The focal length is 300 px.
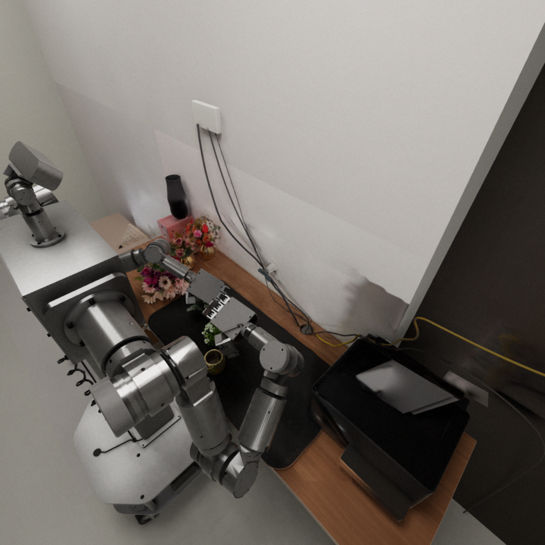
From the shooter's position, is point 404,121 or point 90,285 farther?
point 404,121

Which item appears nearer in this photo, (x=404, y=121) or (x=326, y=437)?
(x=404, y=121)

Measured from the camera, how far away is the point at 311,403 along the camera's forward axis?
2.919ft

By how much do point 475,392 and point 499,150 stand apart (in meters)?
0.624

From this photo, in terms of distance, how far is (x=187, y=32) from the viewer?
3.293 ft

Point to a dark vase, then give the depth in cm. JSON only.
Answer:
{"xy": [178, 208], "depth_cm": 154.2}

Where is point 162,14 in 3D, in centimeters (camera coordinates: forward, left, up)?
(105.1, 38.3, 89.8)

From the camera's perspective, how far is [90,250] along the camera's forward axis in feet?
2.062

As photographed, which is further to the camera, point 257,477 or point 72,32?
point 72,32

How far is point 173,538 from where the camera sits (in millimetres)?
1289

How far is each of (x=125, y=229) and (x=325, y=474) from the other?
7.242ft

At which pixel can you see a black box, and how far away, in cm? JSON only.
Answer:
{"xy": [362, 398], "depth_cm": 83.5}

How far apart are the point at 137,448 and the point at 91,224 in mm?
1878

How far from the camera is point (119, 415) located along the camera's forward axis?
44.5 centimetres

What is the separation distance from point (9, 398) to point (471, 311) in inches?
91.97

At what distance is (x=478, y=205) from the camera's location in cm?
76.9

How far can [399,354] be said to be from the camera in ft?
3.068

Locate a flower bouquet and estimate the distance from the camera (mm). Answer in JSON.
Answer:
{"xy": [182, 247], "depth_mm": 1344}

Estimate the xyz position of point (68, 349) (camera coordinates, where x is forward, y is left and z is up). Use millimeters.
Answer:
(601, 407, -154)

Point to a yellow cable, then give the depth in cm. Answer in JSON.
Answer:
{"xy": [417, 332], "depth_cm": 87.9}

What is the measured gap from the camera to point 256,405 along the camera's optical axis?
64.4 centimetres
